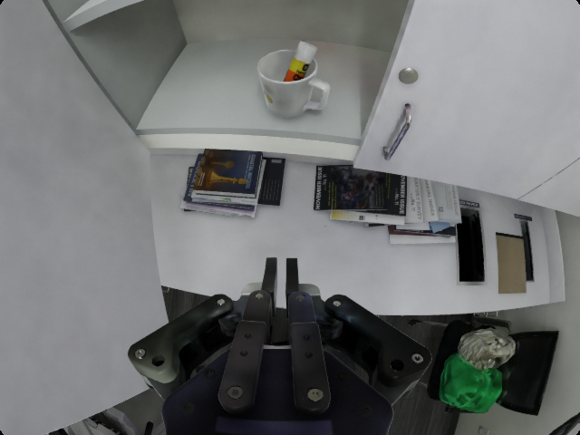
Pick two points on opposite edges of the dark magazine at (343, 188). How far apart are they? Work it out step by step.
Actual size ≈ 27.3 cm
Edges: (315, 188), (385, 188)
Size in the image = 385 - 315 = 70 px
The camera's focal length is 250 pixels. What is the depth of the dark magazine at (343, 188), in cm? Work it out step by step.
Depth = focal length · actual size / size in the image = 250 · 27.3 / 70 = 97.5 cm
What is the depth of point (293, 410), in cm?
6.5
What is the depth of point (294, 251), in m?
0.881
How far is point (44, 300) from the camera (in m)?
0.131
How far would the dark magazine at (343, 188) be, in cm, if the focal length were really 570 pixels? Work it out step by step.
Depth = focal length · actual size / size in the image = 570 · 27.3 / 70 = 222.3 cm
